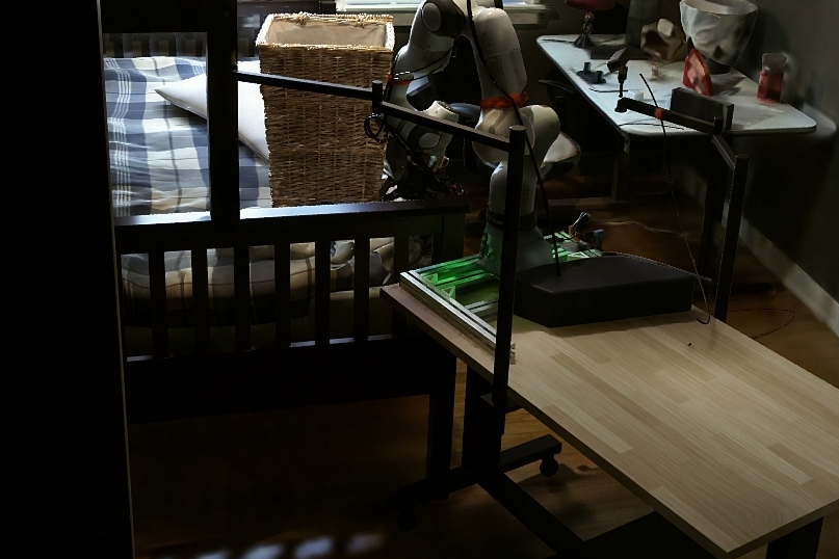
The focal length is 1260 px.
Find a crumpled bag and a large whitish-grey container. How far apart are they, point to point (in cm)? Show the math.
Crumpled bag: pixel (661, 32), depth ≈ 499.0 cm
Large whitish-grey container: pixel (718, 19), depth ≈ 474.0 cm
Gap in the image plane ≈ 18.0 cm
Depth gap = 499.0 − 474.0 = 25.0 cm
Total distance = √(gap in the image plane² + depth gap²) = √(18.0² + 25.0²) = 30.8 cm
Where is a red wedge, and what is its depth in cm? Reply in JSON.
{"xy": [699, 65], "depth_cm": 461.2}
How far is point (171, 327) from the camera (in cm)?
313.4
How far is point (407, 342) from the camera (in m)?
3.284
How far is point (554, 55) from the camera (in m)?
5.013
